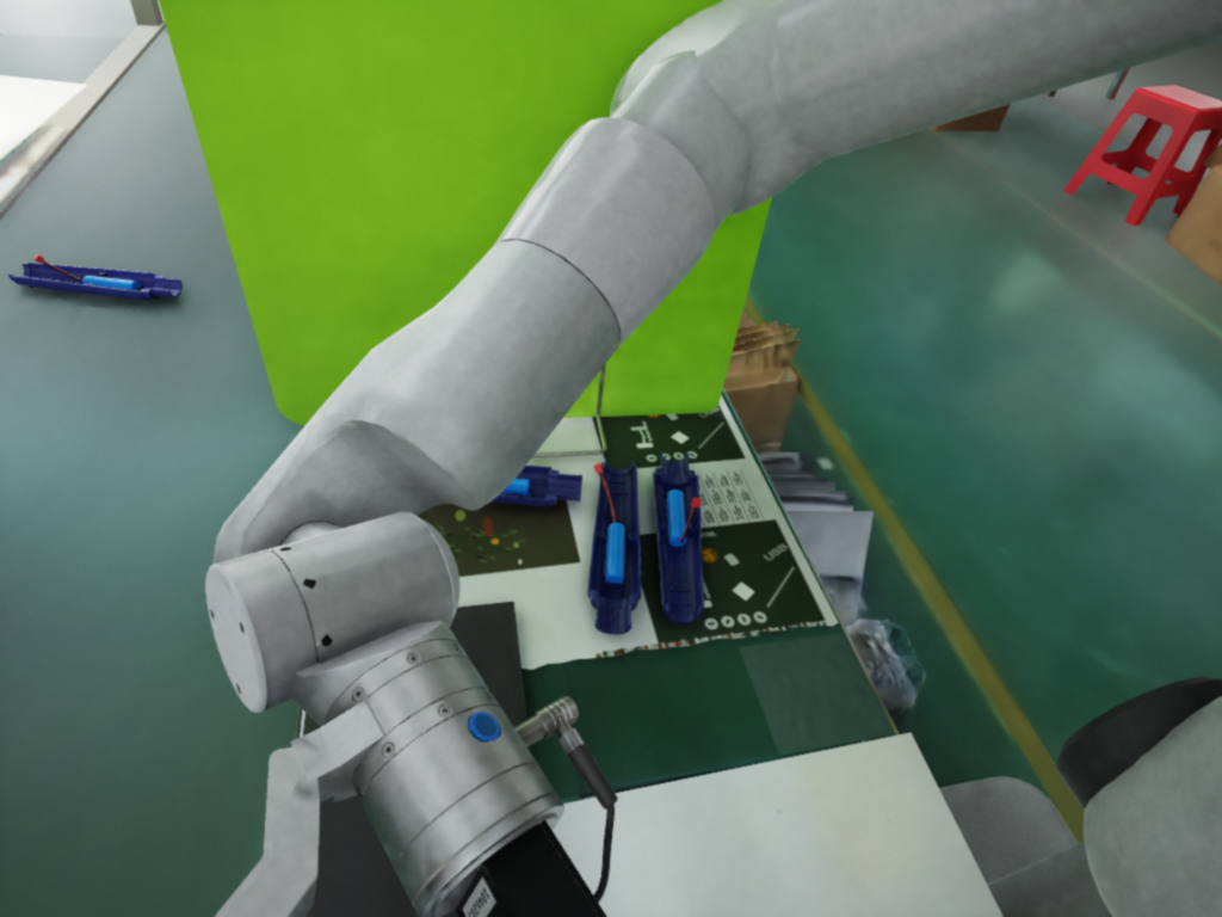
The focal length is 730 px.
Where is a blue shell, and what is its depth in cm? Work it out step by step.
Pixel: (41, 274)
Edges: (23, 269), (182, 288)
Apparent size = √((182 - 23)² + (288 - 269)²) = 160 px
Actual size ≈ 16.9 cm
Depth = focal length · actual size / apparent size = 730 · 16.9 / 160 = 77.1 cm
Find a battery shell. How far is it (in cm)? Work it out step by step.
Pixel: (608, 565)
Edges: (591, 546), (640, 546)
Apparent size = 640 - 591 = 49 px
Actual size ≈ 3.8 cm
Depth = focal length · actual size / apparent size = 730 · 3.8 / 49 = 56.6 cm
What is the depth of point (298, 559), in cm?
27.6
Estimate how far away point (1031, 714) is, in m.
1.355
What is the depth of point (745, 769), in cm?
45.7
